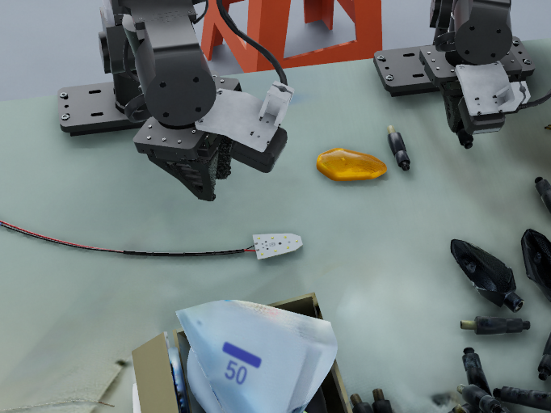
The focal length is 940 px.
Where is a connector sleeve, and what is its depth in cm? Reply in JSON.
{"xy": [496, 327], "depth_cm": 93.7}
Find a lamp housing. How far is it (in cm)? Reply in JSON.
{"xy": [498, 275], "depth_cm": 98.9}
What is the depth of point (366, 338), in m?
0.942
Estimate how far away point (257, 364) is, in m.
0.782
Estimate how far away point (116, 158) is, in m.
1.104
